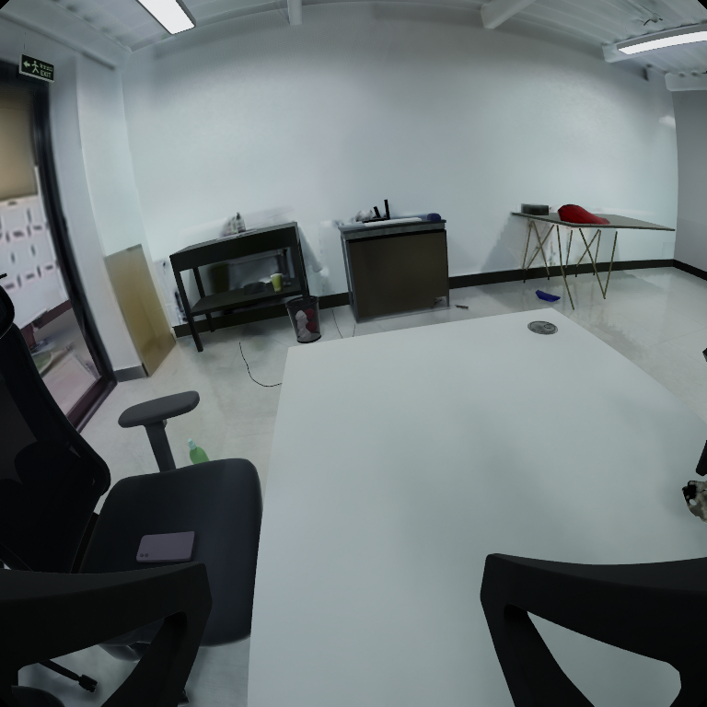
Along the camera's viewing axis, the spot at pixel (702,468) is 7 inches out.
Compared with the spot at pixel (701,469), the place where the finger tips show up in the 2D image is lower.
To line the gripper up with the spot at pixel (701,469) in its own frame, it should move 13 inches to the right and 2 inches down.
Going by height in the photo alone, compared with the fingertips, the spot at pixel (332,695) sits lower.
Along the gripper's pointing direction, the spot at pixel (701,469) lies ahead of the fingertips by 5 inches.
